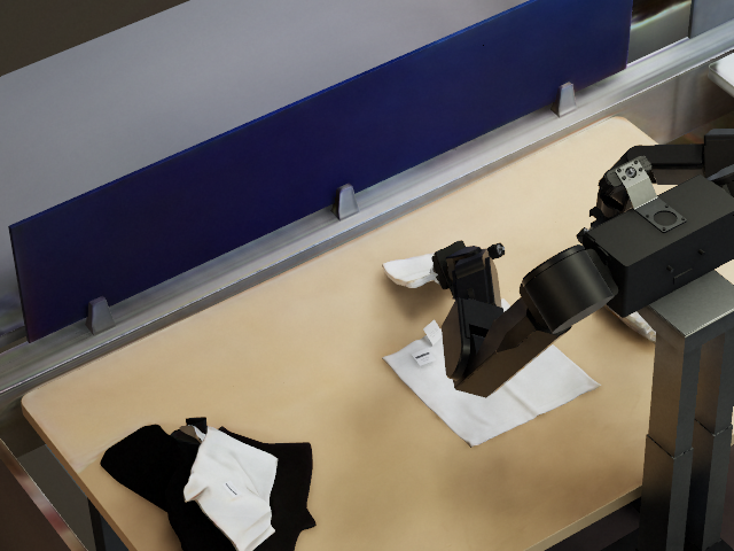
Compute the depth of the white garment at column 237, row 505 in camera coordinates. [feet] Answer in a sentence.
Answer: From the lens, the white garment at column 237, row 505 is about 12.9 feet away.
Tell me the distance from the camera to the folded towel at column 416, row 269. [feet] Answer in a sentence.
Answer: The folded towel at column 416, row 269 is at a depth of 14.7 feet.
Find the real distance, not the image one, between pixel column 286, row 269 and the folded towel at column 416, row 269. [feet] Answer in a sentence.
Answer: Going straight from pixel column 286, row 269 to the folded towel at column 416, row 269 covers 0.9 feet.
Are the camera and pixel column 522, row 296 less than 29 feet apart? Yes or no?
Answer: yes
Looking at this photo, what's the depth of pixel column 352, row 517 in feet? Answer in a sentence.
Answer: From the lens, pixel column 352, row 517 is about 13.2 feet away.
How far off is pixel column 286, row 269 from whoever took this picture in feet? Answer in a sentence.
Answer: Relative to the camera, pixel column 286, row 269 sits at a depth of 14.9 feet.
